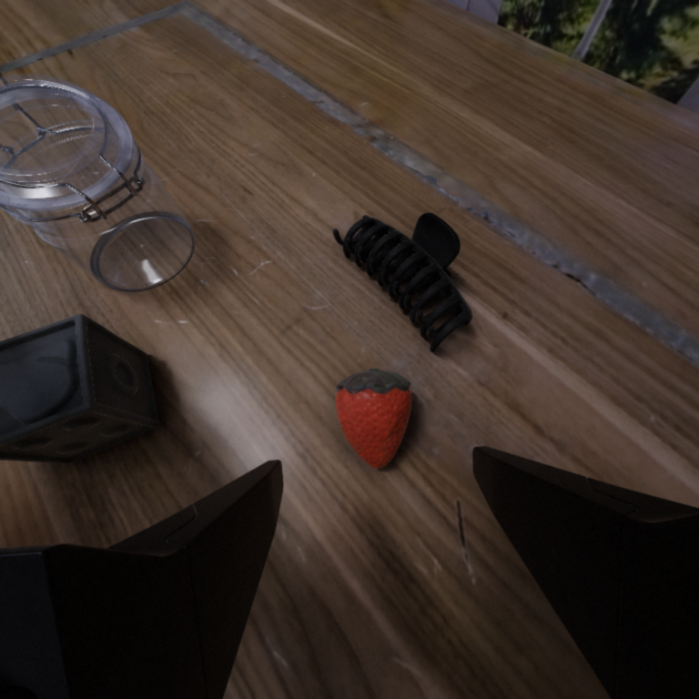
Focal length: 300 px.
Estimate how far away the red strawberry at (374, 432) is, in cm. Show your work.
Actual size ~ 5.4 cm
Edges: (372, 368), (376, 468)
Size in pixels = sqrt((376 - 372)**2 + (468 - 368)**2) = 100 px
Distance = focal length * actual size / size in pixels = 300 * 5.4 / 100 = 16.2 cm
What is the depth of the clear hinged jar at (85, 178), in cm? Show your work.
Actual size ~ 8.4 cm
Edges: (41, 238), (126, 123)
Size in pixels = sqrt((126 - 41)**2 + (238 - 123)**2) = 143 px
Distance = focal length * actual size / size in pixels = 300 * 8.4 / 143 = 17.6 cm
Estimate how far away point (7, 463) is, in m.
0.179
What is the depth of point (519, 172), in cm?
27.4
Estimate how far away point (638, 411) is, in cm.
18.7
